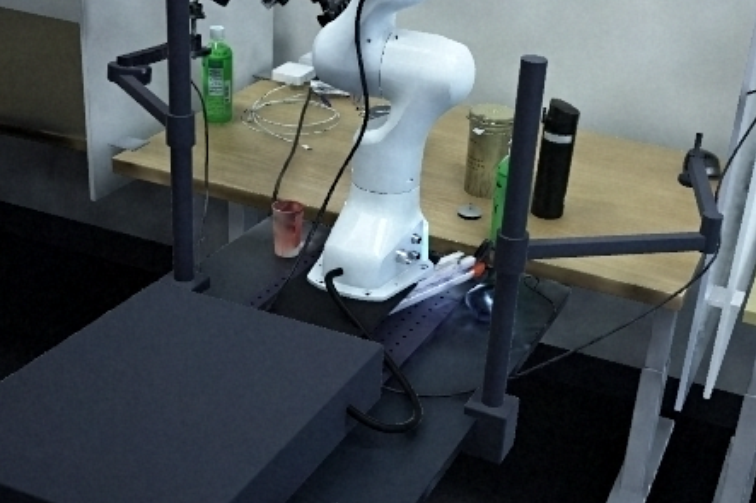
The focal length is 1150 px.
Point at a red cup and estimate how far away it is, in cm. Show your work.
Position in the image: (282, 231)
Edges: (287, 199), (287, 257)
Size in pixels = 257 - 199 = 58 px
True size ≈ 10.1 cm
Distance from the camera = focal length × true size / size in pixels = 1150 × 10.1 / 58 = 200.3 cm
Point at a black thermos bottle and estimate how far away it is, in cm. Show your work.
Position in the image: (543, 203)
Edges: (545, 219), (559, 133)
Size in pixels = √((559 - 545)² + (219 - 133)²) = 87 px
True size ≈ 17.5 cm
Distance from the camera = focal length × true size / size in pixels = 1150 × 17.5 / 87 = 231.3 cm
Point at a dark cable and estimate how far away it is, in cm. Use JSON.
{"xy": [326, 87], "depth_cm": 274.9}
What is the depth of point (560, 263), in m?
2.074
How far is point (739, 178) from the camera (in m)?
2.067
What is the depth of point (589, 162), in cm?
253.4
